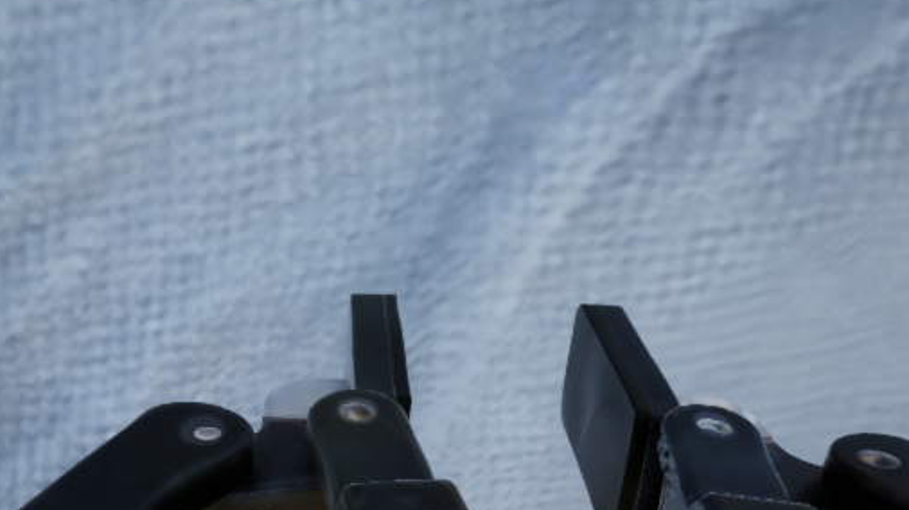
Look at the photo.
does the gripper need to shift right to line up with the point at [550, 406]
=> Yes.
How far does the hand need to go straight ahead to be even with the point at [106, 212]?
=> The point at [106, 212] is 7.5 cm ahead.
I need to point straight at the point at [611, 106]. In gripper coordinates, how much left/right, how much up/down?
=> Go 3.6 cm to the right and 2.5 cm up.
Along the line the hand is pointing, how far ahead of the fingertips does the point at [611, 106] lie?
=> Approximately 6.5 cm.
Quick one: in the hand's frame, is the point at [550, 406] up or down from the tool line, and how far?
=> For the arm to point straight at the point at [550, 406], its up/down shift in the tool frame is 5.0 cm down.
